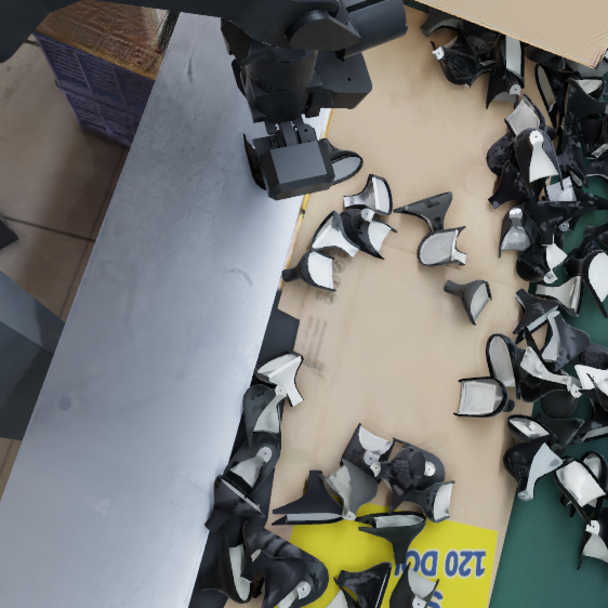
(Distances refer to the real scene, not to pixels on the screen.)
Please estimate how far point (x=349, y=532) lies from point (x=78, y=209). Straight line: 112.0 centimeters.
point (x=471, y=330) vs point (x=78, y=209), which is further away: I'd go with point (x=78, y=209).
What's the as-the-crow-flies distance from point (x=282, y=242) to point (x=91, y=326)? Looks like 21.2 centimeters.
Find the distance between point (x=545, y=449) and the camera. It's about 77.4 centimeters away.
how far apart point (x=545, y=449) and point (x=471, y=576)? approx 15.3 centimeters
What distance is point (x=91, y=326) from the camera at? Roughly 81.7 centimeters from the viewpoint.
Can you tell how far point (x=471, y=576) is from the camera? About 79.2 centimeters from the camera.
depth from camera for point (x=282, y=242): Point (x=282, y=242) sits about 84.6 centimeters away.
